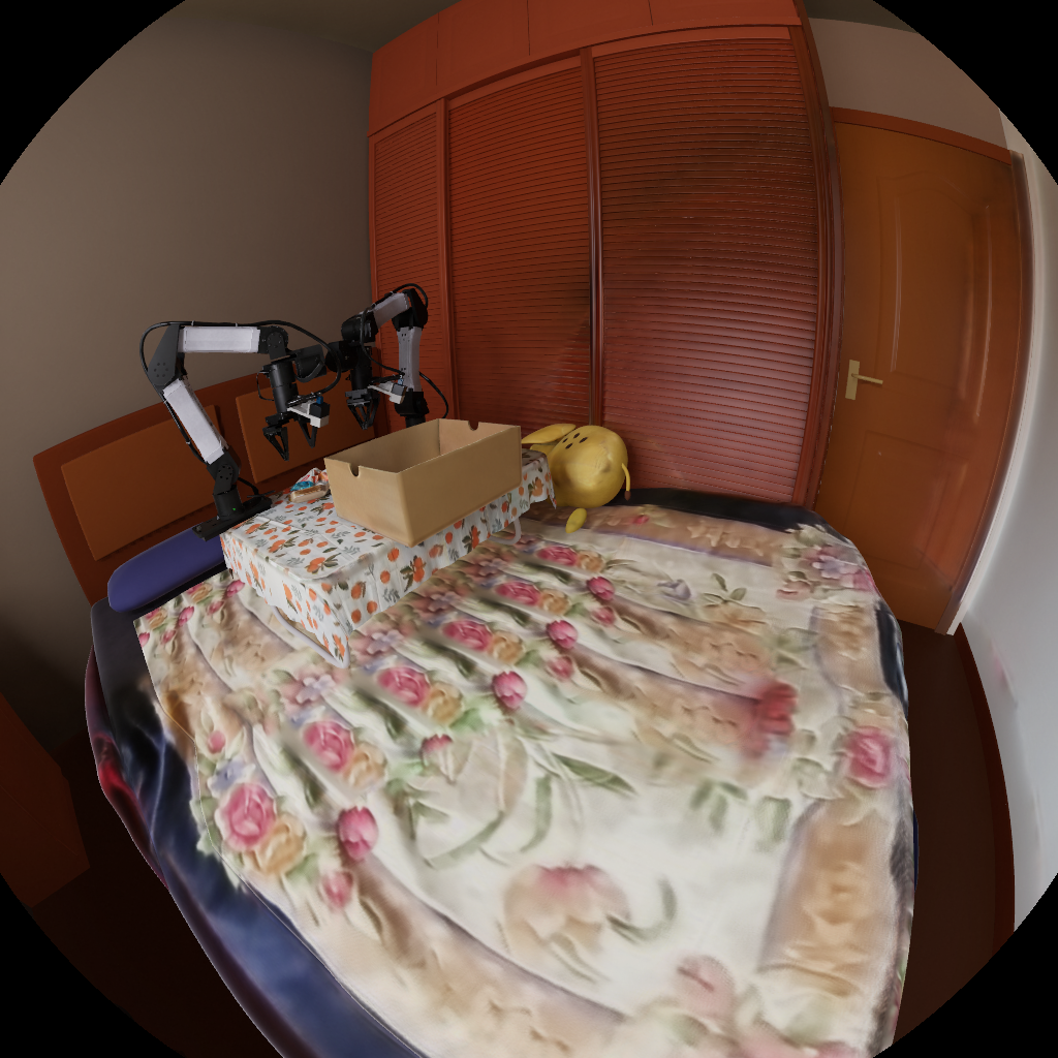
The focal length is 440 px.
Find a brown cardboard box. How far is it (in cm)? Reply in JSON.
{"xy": [409, 475], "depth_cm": 65.1}
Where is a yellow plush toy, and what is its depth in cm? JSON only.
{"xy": [581, 468], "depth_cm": 119.0}
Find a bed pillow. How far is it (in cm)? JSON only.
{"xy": [142, 569], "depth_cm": 95.7}
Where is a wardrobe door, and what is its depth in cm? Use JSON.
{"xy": [742, 370], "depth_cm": 109.3}
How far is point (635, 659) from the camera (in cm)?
81.1
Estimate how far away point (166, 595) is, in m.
1.038
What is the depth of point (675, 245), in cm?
103.7
